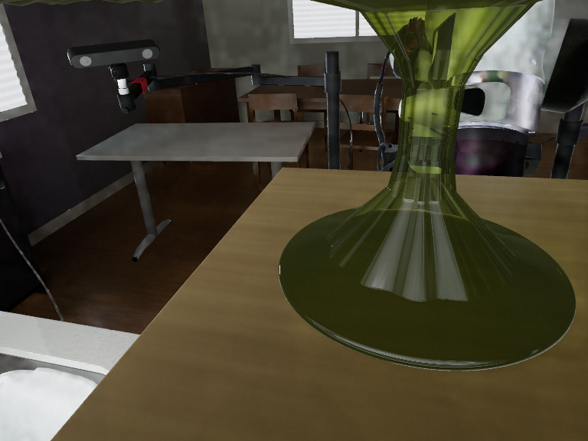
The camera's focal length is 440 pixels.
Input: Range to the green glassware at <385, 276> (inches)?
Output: About 6.3 in.
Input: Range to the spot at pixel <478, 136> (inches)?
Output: About 15.7 in.
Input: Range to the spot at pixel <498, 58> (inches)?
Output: About 15.3 in.
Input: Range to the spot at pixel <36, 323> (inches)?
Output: About 39.7 in.
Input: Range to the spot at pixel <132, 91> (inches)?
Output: About 38.2 in.
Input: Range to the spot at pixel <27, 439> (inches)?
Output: About 38.1 in.
